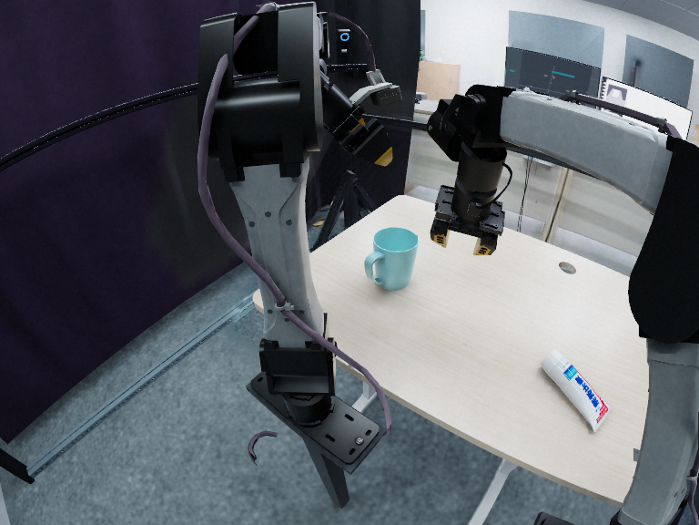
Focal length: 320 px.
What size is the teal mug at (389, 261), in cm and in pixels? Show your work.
Physical span ~ 12.6 cm
Edges: (383, 288), (397, 227)
Apparent span = sqrt((397 - 383)**2 + (288 - 227)**2) = 63 px
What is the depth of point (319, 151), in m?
2.18
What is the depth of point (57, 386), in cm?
97.5
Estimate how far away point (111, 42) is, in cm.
74.7
